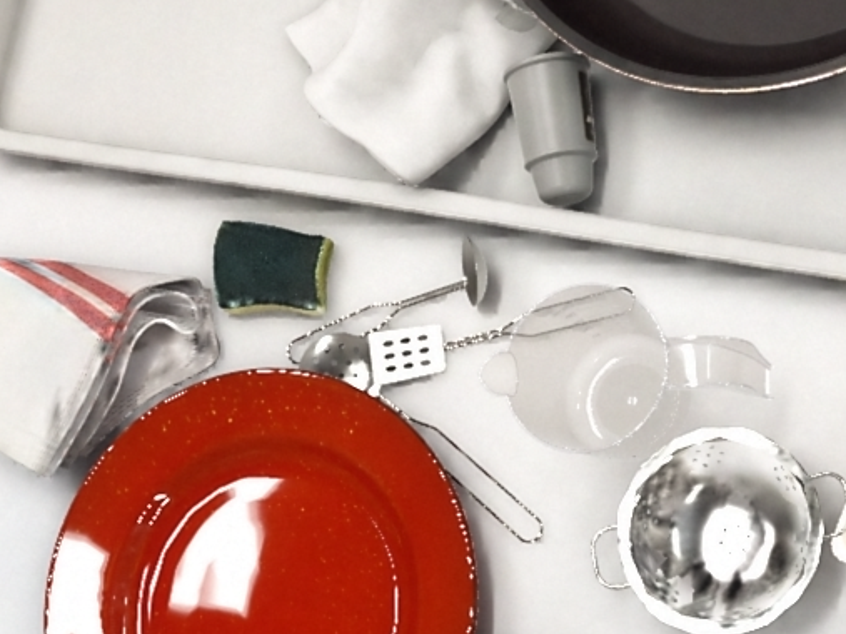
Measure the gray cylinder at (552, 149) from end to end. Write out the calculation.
True span: about 7.7 cm
Edges: (545, 53), (556, 204)
Span in the image = sqrt((556 - 545)^2 + (204 - 53)^2) = 151 px
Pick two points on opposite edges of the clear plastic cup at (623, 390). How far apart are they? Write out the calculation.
True span: about 7.3 cm
Edges: (596, 456), (654, 315)
Span in the image = sqrt((654 - 596)^2 + (456 - 315)^2) = 152 px
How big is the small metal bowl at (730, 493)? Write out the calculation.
True span: about 10.1 cm
Edges: (661, 618), (779, 445)
Span in the image = sqrt((779 - 661)^2 + (618 - 445)^2) = 209 px
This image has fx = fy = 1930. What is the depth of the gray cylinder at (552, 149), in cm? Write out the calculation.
Distance = focal length * true span / span in the image = 1930 * 7.7 / 151 = 98.4 cm
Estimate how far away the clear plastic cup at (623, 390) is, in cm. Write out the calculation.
Distance = focal length * true span / span in the image = 1930 * 7.3 / 152 = 92.7 cm
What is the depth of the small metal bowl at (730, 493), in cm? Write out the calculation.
Distance = focal length * true span / span in the image = 1930 * 10.1 / 209 = 93.3 cm
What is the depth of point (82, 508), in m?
1.078
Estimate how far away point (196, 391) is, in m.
1.063
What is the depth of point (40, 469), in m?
1.067
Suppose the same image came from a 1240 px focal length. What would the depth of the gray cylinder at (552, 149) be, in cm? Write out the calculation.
Distance = focal length * true span / span in the image = 1240 * 7.7 / 151 = 63.2 cm
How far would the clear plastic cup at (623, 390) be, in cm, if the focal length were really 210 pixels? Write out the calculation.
Distance = focal length * true span / span in the image = 210 * 7.3 / 152 = 10.1 cm
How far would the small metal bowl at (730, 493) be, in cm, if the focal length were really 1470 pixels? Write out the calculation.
Distance = focal length * true span / span in the image = 1470 * 10.1 / 209 = 71.0 cm
